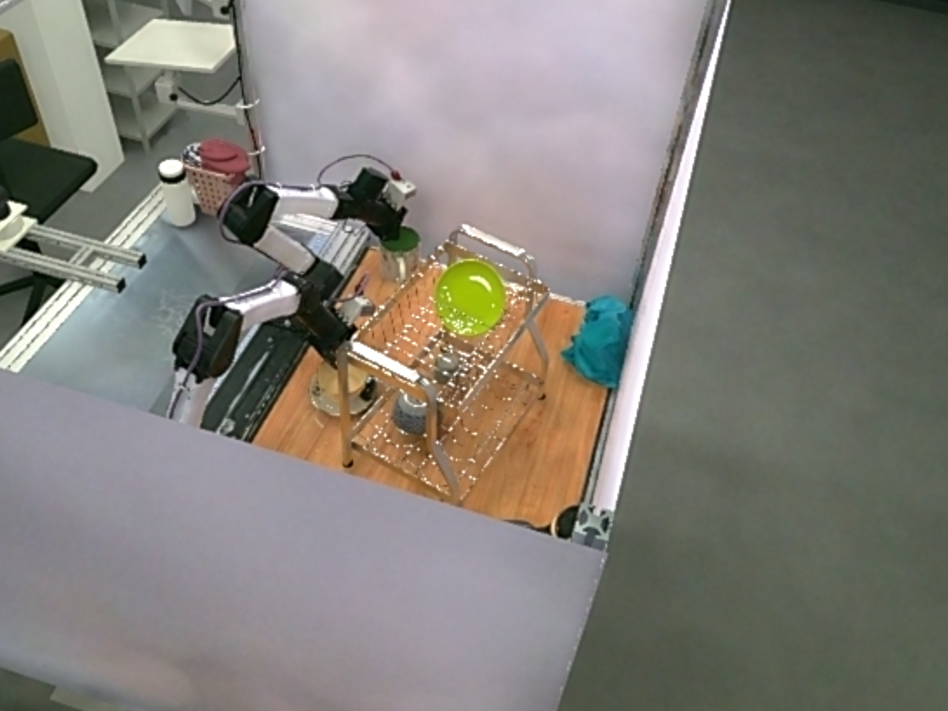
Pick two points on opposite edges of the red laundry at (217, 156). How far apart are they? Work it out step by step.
True span ~ 13.2 cm
Opposite edges: (200, 148), (246, 171)
Span in the image = sqrt((246 - 200)**2 + (171 - 148)**2) = 51 px
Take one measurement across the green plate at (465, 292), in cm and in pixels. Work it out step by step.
True span ~ 14.7 cm
Opposite edges: (435, 297), (505, 297)
Span in the image = 505 - 435 = 70 px
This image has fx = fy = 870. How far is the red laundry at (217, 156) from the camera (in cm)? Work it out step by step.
Depth = focal length * true span / span in the image = 870 * 13.2 / 51 = 225.2 cm
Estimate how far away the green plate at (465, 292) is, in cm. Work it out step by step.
Depth = focal length * true span / span in the image = 870 * 14.7 / 70 = 182.7 cm
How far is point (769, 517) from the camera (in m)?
2.722
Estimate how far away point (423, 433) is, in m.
1.841
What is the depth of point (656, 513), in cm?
268.8
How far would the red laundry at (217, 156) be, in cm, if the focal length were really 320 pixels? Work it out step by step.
Depth = focal length * true span / span in the image = 320 * 13.2 / 51 = 82.8 cm
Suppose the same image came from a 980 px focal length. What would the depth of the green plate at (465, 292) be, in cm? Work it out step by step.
Depth = focal length * true span / span in the image = 980 * 14.7 / 70 = 205.8 cm
